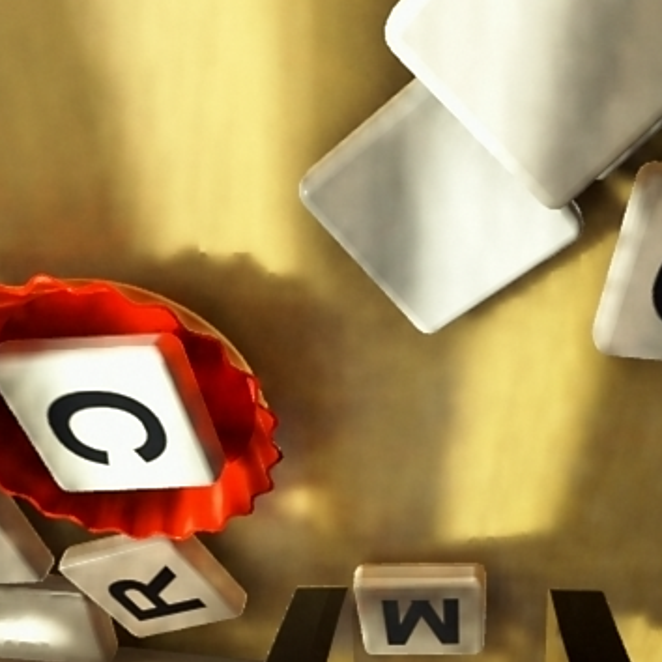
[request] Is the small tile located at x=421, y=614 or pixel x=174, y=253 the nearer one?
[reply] pixel x=174, y=253
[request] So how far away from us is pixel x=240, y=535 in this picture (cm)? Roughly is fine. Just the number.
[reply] 9
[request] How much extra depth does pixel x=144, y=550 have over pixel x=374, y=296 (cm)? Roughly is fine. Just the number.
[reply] 2
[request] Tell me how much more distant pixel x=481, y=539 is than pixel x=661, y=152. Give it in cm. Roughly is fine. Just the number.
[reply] 3
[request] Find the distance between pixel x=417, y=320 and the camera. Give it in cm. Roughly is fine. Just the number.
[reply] 6
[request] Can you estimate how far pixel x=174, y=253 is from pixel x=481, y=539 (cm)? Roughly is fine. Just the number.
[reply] 5
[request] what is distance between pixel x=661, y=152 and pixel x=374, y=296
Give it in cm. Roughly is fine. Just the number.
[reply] 3
